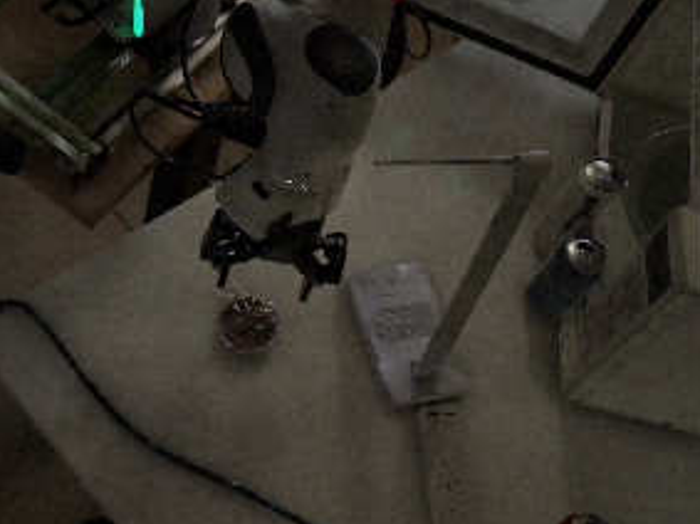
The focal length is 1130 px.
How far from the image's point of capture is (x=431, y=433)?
1.300 meters

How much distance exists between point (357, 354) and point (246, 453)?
193mm

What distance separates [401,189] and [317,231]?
0.373 m

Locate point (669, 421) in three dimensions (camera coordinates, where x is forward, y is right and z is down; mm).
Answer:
(1397, 404, 201)

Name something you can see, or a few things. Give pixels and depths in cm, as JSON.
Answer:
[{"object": "dark power cable", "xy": [179, 460], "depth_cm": 122.3}, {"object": "tall silver can", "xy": [587, 184], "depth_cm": 139.8}, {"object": "short blue can", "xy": [552, 280], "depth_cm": 139.9}, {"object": "wrapped snack", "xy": [233, 320], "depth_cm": 130.0}, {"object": "white desk lamp", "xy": [394, 342], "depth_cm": 136.5}]

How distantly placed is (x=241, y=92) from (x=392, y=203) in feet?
1.489

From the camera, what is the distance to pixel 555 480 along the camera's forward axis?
4.428 ft

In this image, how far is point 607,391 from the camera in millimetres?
1356

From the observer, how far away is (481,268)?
1.185 metres

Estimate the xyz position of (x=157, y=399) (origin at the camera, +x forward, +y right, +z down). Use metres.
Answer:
(1.264, -0.216, 0.155)

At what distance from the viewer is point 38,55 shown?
1.455 metres

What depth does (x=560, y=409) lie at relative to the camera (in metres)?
1.403

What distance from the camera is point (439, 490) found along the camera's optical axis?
4.154ft

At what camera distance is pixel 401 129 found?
1.556m
